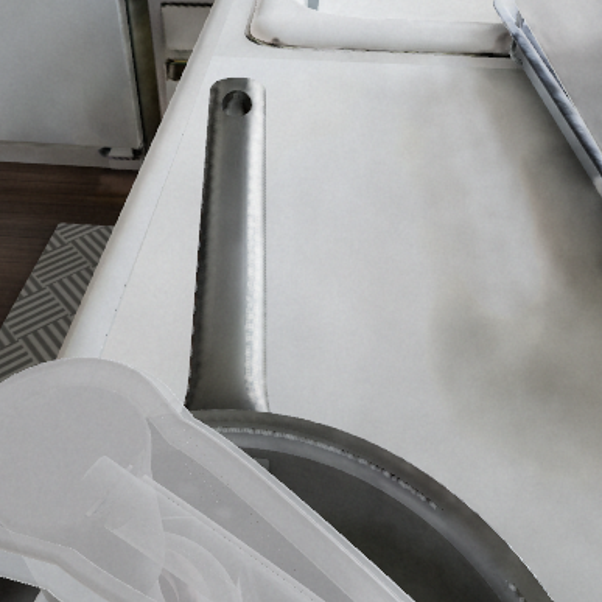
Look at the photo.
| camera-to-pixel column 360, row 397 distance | 28.2 cm |
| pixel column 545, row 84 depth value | 43.3 cm |
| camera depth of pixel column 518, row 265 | 35.5 cm |
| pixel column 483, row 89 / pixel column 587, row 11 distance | 14.5 cm |
